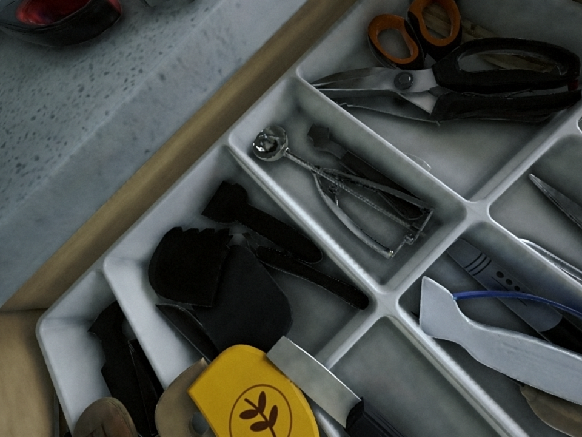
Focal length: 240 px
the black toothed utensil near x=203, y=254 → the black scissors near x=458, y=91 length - 11.9 in
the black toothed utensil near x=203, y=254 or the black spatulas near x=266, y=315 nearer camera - the black spatulas
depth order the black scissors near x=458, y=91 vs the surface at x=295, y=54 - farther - the surface at x=295, y=54
